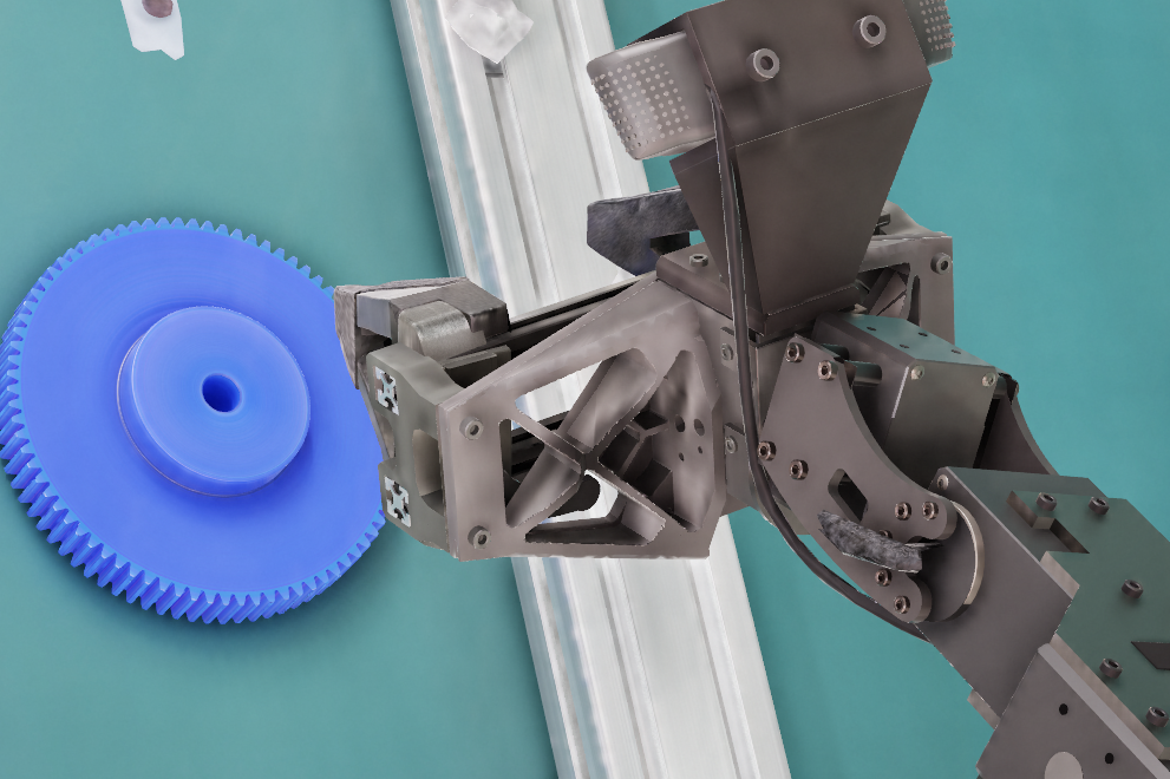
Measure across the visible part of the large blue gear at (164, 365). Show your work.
Actual size ≈ 12.4 cm
Opposite edges: (123, 225), (240, 623)
Apparent size = sqrt((240 - 123)^2 + (623 - 225)^2) = 415 px
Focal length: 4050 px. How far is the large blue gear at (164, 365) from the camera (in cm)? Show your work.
Depth = focal length * actual size / apparent size = 4050 * 12.4 / 415 = 121.0 cm
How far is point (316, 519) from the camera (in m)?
1.169
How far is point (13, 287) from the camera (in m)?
1.181
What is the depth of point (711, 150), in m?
0.903
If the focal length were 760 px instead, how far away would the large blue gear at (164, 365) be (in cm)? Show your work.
Depth = focal length * actual size / apparent size = 760 * 12.4 / 415 = 22.7 cm
